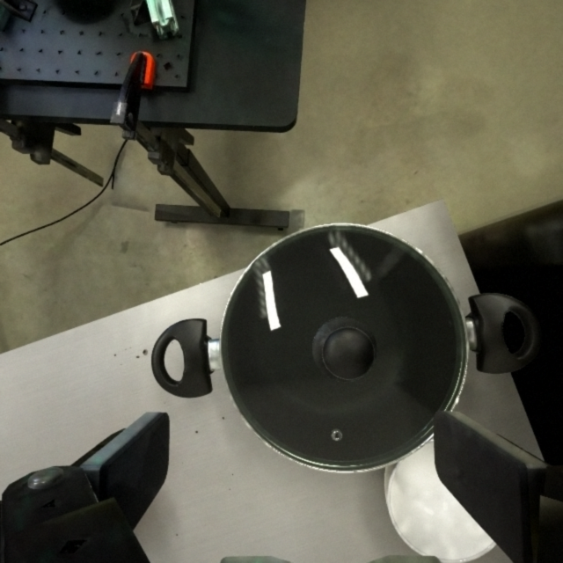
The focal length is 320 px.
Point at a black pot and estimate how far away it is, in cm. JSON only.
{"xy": [489, 308], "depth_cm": 31.7}
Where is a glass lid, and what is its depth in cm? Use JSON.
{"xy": [338, 365], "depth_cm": 26.9}
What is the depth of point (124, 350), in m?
0.436
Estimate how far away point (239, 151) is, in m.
1.381
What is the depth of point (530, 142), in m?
1.339
